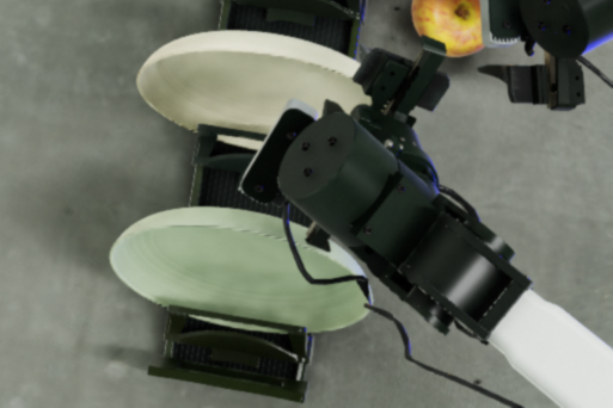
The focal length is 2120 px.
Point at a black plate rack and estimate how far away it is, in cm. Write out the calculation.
Position in the image: (219, 356)
Endpoints: (163, 339), (306, 365)
Size in the image = sqrt((306 - 163)^2 + (365 - 339)^2) = 145 px
Physical size: about 11.2 cm
Distance = focal length * physical size / size in the image = 2120 * 11.2 / 145 = 163.8 cm
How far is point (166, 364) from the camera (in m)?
1.605
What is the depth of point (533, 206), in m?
1.651
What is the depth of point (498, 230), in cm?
165.1
